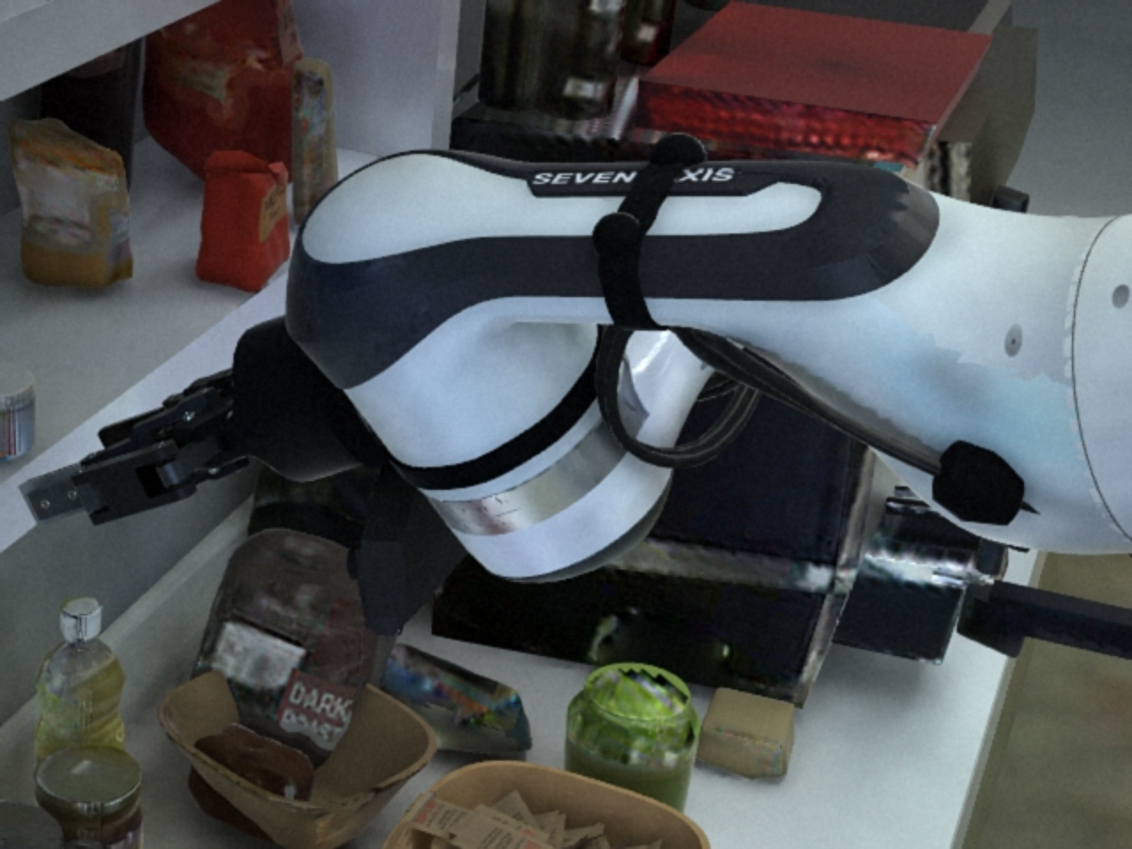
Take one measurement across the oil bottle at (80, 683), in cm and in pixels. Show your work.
Actual span ≈ 10.6 cm
Endpoints: (80, 596), (80, 744)
Span in the image = 744 − 596 = 148 px
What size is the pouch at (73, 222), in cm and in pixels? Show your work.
Actual span ≈ 9.9 cm
Endpoints: (64, 124), (80, 286)
Span in the image = √((80 − 64)² + (286 − 124)²) = 163 px
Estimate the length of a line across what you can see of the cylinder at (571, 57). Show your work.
Actual span ≈ 6.4 cm
Endpoints: (539, 54), (619, 62)
Span in the image = √((619 − 539)² + (62 − 54)²) = 80 px
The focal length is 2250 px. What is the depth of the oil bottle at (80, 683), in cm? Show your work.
Depth = focal length × actual span / span in the image = 2250 × 10.6 / 148 = 161.1 cm
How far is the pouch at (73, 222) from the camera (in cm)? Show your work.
Depth = focal length × actual span / span in the image = 2250 × 9.9 / 163 = 136.7 cm
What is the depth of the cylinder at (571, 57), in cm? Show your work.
Depth = focal length × actual span / span in the image = 2250 × 6.4 / 80 = 180.0 cm
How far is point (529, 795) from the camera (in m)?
1.663
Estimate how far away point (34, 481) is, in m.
1.035
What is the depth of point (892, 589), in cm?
191.5
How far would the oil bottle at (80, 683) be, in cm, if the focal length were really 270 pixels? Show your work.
Depth = focal length × actual span / span in the image = 270 × 10.6 / 148 = 19.3 cm
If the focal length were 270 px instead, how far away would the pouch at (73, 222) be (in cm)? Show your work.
Depth = focal length × actual span / span in the image = 270 × 9.9 / 163 = 16.4 cm
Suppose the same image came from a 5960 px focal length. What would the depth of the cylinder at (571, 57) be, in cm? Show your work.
Depth = focal length × actual span / span in the image = 5960 × 6.4 / 80 = 476.8 cm
